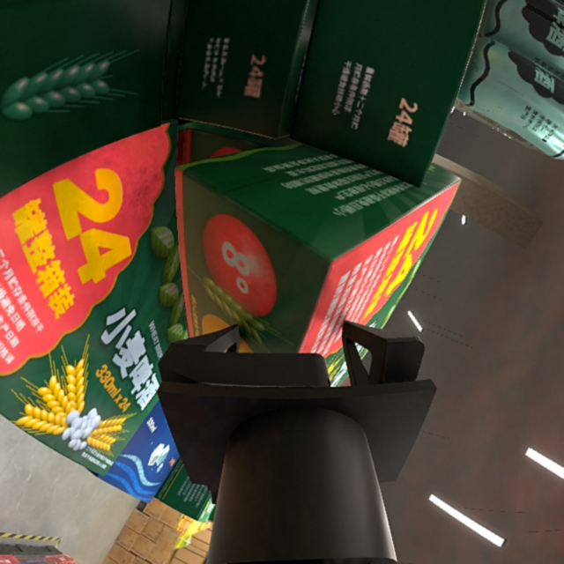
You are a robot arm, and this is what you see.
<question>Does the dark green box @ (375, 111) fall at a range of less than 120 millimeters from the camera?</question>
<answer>No</answer>
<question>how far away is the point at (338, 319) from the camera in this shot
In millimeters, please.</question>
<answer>Around 179 millimeters</answer>
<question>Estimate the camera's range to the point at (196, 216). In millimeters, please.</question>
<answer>Around 171 millimeters</answer>
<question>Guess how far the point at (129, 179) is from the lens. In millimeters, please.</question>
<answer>Around 217 millimeters</answer>
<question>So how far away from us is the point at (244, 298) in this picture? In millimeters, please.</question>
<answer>Around 173 millimeters</answer>
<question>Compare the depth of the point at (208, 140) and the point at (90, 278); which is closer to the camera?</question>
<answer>The point at (90, 278)</answer>
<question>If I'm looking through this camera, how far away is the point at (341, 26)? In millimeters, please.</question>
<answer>Around 155 millimeters</answer>
